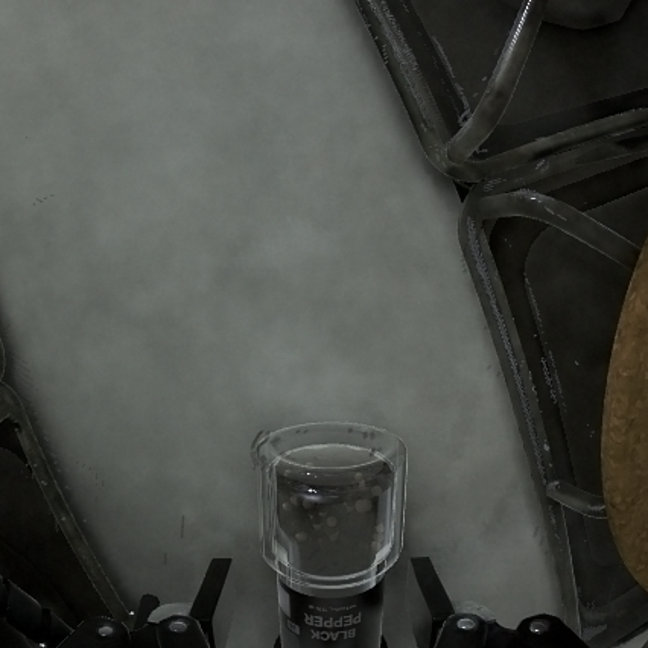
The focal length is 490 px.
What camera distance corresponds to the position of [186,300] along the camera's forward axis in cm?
15.9

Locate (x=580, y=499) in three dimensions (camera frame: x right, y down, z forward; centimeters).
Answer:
(8.4, 5.8, 13.9)

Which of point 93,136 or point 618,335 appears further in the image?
point 93,136

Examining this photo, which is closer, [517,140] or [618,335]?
[618,335]

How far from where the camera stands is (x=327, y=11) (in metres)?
0.15

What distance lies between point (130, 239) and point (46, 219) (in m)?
0.04

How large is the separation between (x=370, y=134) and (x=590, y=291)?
0.10 meters

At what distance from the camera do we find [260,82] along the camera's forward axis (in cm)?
15.2

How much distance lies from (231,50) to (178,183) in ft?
0.17

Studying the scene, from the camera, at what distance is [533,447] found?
0.15m

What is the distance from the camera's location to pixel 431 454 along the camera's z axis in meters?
0.16

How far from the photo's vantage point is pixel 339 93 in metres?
0.15

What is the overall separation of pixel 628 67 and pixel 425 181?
0.407ft

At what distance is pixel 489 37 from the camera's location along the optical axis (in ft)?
0.55

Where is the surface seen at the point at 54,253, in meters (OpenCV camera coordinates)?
(-0.098, -0.025, 0.157)

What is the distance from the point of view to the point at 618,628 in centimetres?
16.6
